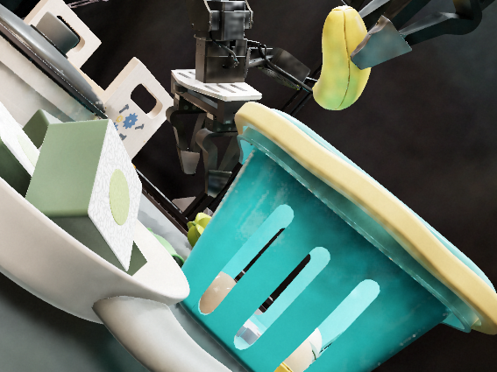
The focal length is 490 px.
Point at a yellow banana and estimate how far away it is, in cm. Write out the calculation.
Pixel: (347, 77)
Edge pixels: (335, 110), (354, 8)
Span in the image = √((354 − 335)² + (110 − 8)²) = 104 px
True span ≈ 7.6 cm
Distance from the camera = focal length × true span ÷ span in the image = 490 × 7.6 ÷ 104 = 35.8 cm
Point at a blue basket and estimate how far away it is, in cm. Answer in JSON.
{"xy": [355, 280], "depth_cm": 27.4}
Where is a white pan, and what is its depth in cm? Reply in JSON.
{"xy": [105, 298], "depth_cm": 15.2}
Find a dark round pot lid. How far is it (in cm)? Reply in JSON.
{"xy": [50, 39], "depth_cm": 32.4}
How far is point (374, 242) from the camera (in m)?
0.257
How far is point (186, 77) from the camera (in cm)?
55.5
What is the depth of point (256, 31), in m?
0.765
